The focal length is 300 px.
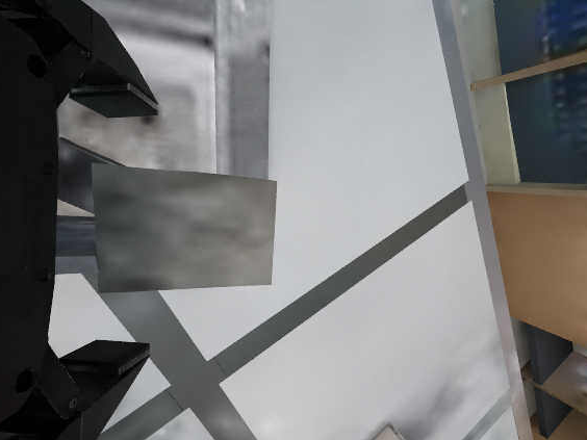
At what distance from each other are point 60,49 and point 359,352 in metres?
0.541

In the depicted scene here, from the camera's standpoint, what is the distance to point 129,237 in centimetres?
14.7

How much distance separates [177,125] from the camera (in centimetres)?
33.3

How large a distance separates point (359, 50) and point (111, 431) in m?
0.596

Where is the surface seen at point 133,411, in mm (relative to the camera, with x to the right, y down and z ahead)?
(-199, 240, 365)

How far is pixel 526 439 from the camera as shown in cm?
83.5

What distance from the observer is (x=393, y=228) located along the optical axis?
50.3 centimetres

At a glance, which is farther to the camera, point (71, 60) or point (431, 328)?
point (431, 328)

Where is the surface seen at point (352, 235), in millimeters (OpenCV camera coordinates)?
(94, 25, 468)

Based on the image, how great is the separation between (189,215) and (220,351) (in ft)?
1.009

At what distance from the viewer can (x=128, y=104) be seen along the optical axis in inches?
5.03

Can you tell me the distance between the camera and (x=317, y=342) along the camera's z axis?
0.470 metres

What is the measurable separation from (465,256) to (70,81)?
665 mm

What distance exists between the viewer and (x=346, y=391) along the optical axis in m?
0.511

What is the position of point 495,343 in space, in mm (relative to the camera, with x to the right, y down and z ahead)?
(478, 293, 691)

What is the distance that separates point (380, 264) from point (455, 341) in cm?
29.3

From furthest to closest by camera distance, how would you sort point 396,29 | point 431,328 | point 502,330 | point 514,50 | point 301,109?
point 514,50 > point 502,330 > point 431,328 > point 396,29 > point 301,109

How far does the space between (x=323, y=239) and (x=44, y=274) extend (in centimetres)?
39.6

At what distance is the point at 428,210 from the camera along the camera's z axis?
1.746 feet

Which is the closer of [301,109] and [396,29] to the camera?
[301,109]

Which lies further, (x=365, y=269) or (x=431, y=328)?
(x=431, y=328)

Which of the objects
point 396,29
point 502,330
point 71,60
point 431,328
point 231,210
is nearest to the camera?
point 71,60

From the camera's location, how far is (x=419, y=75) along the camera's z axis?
1.569 ft
